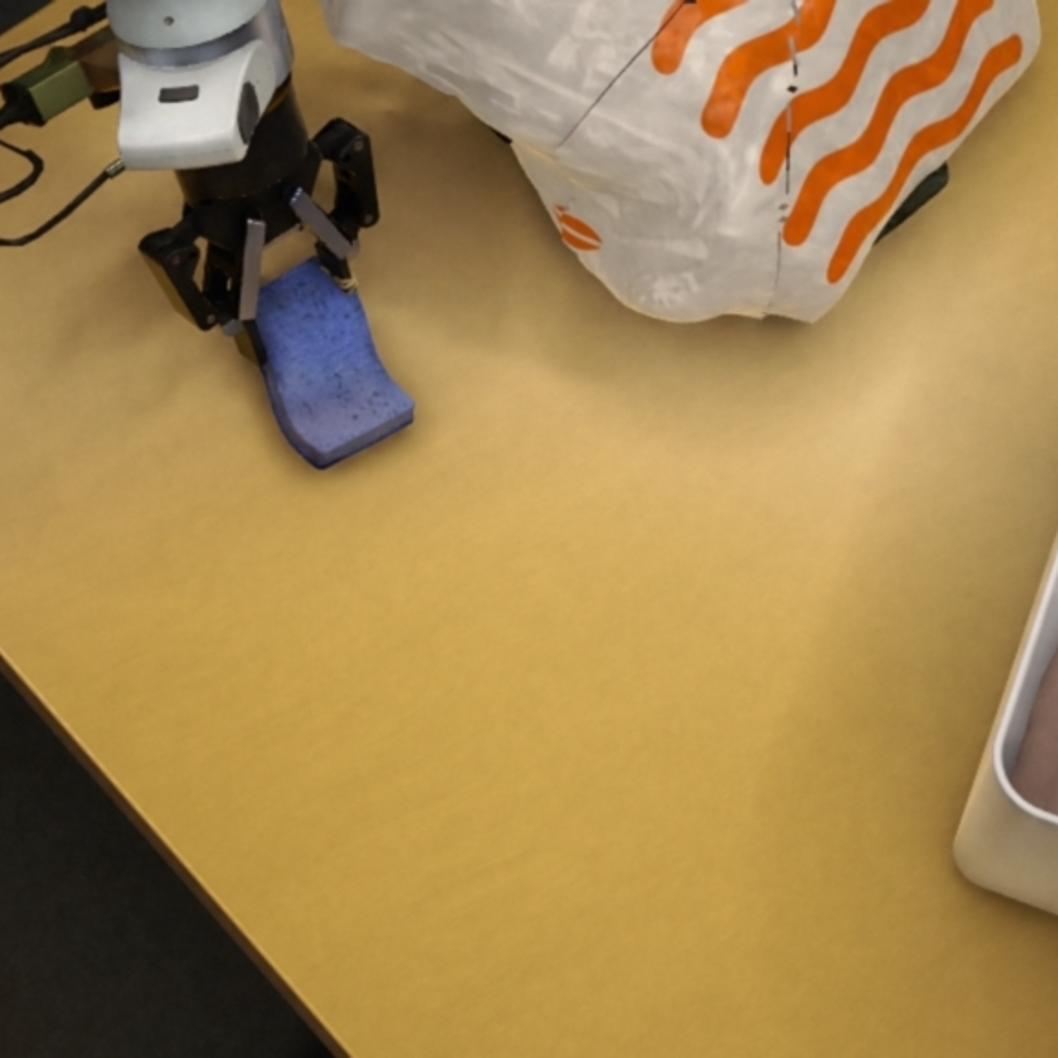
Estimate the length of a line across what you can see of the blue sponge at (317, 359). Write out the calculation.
Real size ≈ 11.1 cm
Opposite edges: (275, 279), (365, 448)
Apparent size = √((365 - 275)² + (448 - 279)²) = 191 px
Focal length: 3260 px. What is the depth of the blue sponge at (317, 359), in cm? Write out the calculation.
Depth = focal length × real size / apparent size = 3260 × 11.1 / 191 = 189.5 cm
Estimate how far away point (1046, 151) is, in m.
1.956
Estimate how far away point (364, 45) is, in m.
1.792
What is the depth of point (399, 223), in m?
1.892
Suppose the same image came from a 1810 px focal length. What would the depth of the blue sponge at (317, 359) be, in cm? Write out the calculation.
Depth = focal length × real size / apparent size = 1810 × 11.1 / 191 = 105.2 cm
